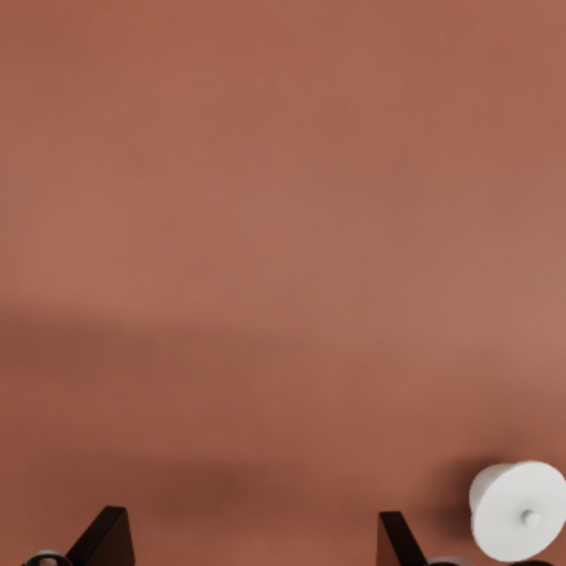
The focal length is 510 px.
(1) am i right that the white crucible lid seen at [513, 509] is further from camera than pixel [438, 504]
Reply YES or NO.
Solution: NO
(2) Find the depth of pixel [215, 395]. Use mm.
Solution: 240 millimetres
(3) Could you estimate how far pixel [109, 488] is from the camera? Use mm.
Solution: 237 millimetres
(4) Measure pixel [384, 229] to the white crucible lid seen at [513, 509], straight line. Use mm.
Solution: 147 millimetres
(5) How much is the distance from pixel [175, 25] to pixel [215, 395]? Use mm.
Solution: 198 millimetres
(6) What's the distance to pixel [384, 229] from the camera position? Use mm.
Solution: 245 millimetres
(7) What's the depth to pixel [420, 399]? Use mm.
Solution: 240 millimetres
